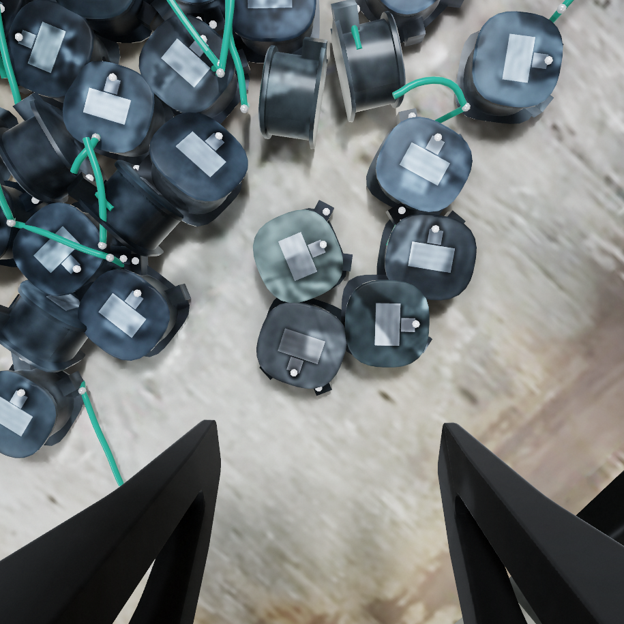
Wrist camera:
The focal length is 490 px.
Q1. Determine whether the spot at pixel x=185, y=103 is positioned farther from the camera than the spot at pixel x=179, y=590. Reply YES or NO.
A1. YES

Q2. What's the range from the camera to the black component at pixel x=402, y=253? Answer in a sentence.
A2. The camera is separated from the black component at pixel x=402, y=253 by 0.188 metres.

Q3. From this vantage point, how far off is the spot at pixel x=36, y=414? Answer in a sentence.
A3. The camera depth at the spot at pixel x=36, y=414 is 0.201 metres.

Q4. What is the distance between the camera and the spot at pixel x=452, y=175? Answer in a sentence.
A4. The camera is separated from the spot at pixel x=452, y=175 by 0.183 metres.

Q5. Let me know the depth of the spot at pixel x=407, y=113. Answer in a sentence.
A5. The depth of the spot at pixel x=407, y=113 is 0.193 metres.

